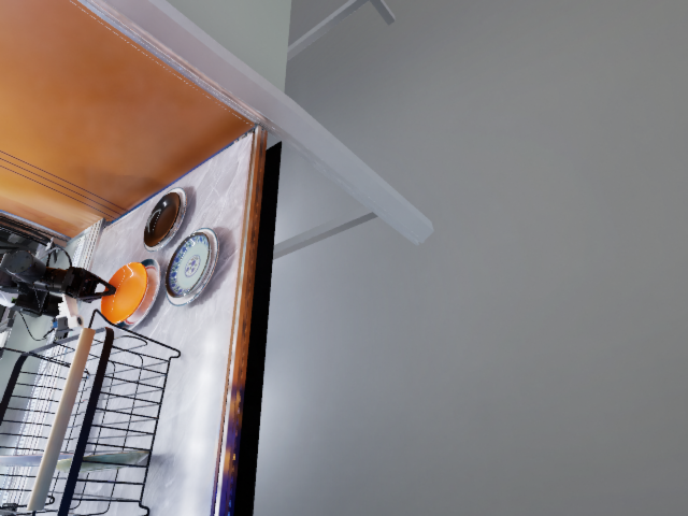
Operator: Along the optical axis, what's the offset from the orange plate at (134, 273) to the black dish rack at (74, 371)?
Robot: -38.3cm
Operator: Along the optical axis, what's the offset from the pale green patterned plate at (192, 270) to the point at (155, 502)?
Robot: -19.0cm
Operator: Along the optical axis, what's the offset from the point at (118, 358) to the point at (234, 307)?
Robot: -19.3cm
